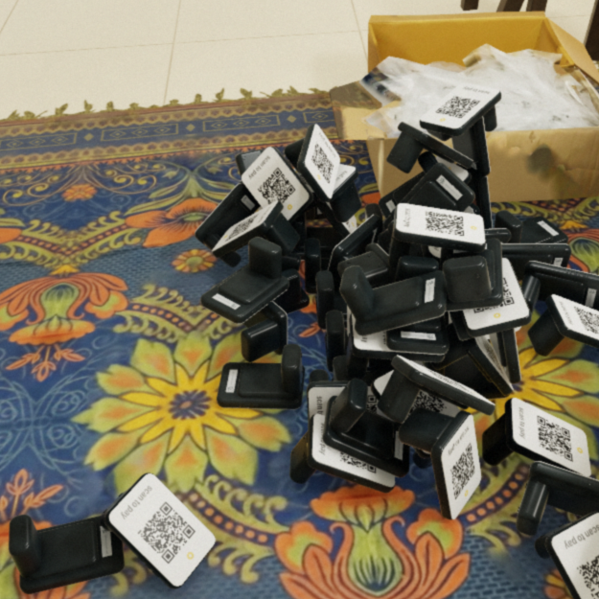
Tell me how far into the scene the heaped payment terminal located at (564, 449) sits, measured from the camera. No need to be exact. 1.3 m.
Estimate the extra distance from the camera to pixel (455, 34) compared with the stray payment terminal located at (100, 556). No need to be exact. 1.1 m.
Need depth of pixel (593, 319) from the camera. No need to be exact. 1.5 m.
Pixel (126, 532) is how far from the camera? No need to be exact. 1.2 m.
